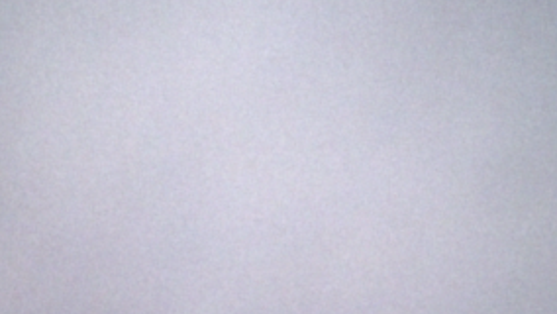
I want to know how far the spot at x=187, y=293 is from the camera. A rough figure will do.
Estimated at 52cm.
Less than 87cm between the lens and the spot at x=271, y=283? Return a boolean.
True
What's the distance from my viewpoint to the spot at x=210, y=313? A rough figure will do.
Around 53cm.
how far away is the spot at x=40, y=157 from the camera in this shot
A rough figure will do.
47cm from the camera.
